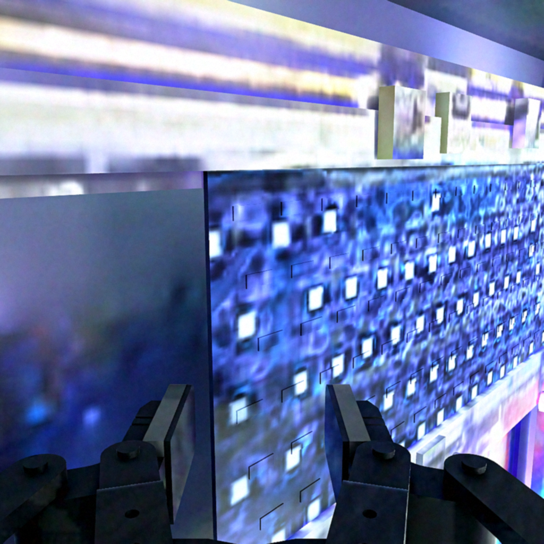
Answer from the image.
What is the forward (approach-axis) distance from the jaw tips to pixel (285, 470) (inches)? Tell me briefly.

0.5 inches along the approach axis.

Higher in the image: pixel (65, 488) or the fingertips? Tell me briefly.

In the image, the fingertips appear higher than pixel (65, 488).

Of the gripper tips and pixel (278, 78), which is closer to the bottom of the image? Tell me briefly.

The gripper tips are closer to the bottom edge than pixel (278, 78).

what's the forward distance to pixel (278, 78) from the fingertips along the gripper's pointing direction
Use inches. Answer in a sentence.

It's 0.6 inches.

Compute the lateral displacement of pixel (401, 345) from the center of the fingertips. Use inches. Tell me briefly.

For pixel (401, 345): 2.2 inches right.

